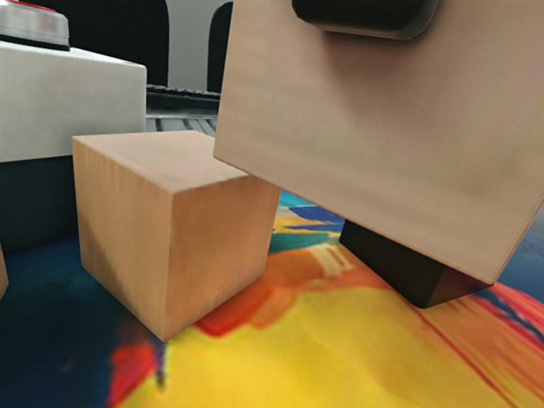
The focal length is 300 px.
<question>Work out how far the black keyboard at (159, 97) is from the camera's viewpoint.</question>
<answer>In camera coordinates, the black keyboard at (159, 97) has a depth of 0.441 m.</answer>
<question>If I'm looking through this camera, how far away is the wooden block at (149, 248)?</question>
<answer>The wooden block at (149, 248) lies at roughly 0.097 m from the camera.</answer>
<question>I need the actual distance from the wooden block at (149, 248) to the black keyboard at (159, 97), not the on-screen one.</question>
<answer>The actual distance between the wooden block at (149, 248) and the black keyboard at (159, 97) is close to 0.403 m.</answer>
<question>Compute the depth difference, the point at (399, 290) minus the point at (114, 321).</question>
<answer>The depth of the point at (399, 290) exceeds that of the point at (114, 321) by 0.049 m.</answer>
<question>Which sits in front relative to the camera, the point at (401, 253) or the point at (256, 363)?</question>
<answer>Looking at the point at (401, 253) and the point at (256, 363), what sits nearer the lens is the point at (256, 363).</answer>
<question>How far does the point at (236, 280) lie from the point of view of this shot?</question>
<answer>The distance from the camera to the point at (236, 280) is 0.131 m.</answer>
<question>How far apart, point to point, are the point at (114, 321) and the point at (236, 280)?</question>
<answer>The straight-line distance between the point at (114, 321) and the point at (236, 280) is 0.048 m.</answer>
